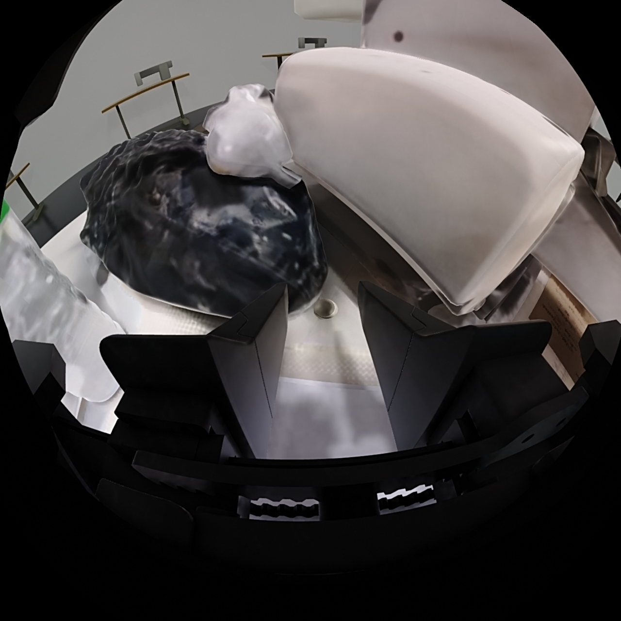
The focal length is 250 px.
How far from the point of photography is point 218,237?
0.140 m

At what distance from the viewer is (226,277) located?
0.432 ft

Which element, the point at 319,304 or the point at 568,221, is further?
the point at 319,304

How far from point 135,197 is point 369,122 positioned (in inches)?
6.19

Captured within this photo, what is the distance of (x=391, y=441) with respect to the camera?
0.115 meters

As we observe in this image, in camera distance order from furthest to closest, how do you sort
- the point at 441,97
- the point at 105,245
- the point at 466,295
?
the point at 105,245, the point at 466,295, the point at 441,97

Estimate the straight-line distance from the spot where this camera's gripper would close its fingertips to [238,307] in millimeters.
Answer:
52

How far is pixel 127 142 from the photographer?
169mm

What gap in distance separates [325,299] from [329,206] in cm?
10.1

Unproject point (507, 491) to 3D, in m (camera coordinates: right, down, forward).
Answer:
(0.021, 0.020, 0.016)

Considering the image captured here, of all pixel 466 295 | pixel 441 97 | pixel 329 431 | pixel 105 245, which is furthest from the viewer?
pixel 105 245

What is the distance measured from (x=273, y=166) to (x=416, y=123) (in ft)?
0.313

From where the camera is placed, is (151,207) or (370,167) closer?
(370,167)

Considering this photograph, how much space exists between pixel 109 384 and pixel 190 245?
0.106m

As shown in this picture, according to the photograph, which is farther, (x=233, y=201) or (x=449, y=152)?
(x=233, y=201)

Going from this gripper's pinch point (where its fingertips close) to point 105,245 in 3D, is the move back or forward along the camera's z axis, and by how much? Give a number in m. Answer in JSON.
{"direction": "forward", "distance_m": 0.039}

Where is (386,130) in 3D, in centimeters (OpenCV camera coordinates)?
(3.2, -7.4, 8.2)

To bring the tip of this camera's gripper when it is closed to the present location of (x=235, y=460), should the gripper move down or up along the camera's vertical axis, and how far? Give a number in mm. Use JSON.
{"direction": "down", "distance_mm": 39}

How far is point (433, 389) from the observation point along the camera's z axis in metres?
0.053

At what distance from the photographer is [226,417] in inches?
1.97

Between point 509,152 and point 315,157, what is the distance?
108 mm

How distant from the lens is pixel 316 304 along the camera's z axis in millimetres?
161

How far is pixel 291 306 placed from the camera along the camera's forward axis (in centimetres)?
14.9

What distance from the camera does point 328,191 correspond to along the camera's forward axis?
22.6cm

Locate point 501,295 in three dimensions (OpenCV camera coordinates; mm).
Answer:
(130, -10, 136)

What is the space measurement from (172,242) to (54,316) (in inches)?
3.39

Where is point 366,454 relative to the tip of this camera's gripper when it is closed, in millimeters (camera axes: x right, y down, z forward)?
(23, 83, 1)
